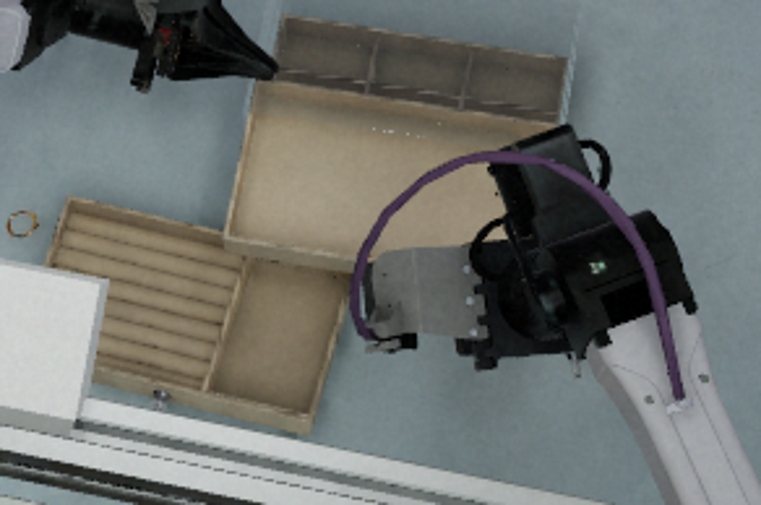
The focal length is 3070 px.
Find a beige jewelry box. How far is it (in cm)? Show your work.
Pixel: (394, 66)
Endpoints: (258, 37), (570, 83)
Span in the image = √((570 − 258)² + (83 − 37)²) = 315 px
Actual span ≈ 23.5 cm
Depth = focal length × actual span / span in the image = 3070 × 23.5 / 315 = 229.0 cm
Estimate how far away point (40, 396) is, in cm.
120.2
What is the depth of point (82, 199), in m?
2.321
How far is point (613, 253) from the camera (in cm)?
176.6
